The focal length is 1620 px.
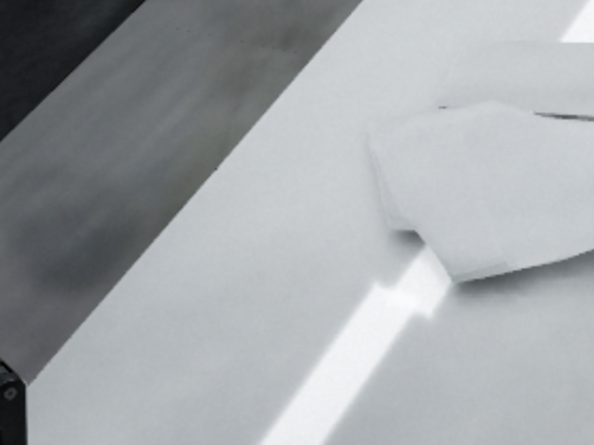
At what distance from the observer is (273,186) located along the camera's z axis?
103.6 centimetres

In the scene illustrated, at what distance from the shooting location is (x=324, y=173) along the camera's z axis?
40.76 inches

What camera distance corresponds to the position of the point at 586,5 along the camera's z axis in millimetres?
1119

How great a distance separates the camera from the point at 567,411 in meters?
0.847

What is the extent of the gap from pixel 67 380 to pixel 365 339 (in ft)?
0.566

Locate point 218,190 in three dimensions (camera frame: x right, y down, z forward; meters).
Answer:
(-0.050, -0.021, 1.043)

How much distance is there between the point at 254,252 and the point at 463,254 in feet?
0.440

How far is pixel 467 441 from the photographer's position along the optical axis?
846 millimetres

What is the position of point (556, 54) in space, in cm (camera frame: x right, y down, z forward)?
(17.5, -11.3, 107.8)

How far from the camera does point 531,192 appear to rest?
37.63 inches

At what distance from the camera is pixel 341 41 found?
44.96 inches

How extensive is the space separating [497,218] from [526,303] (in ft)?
0.204

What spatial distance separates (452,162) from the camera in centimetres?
99.3
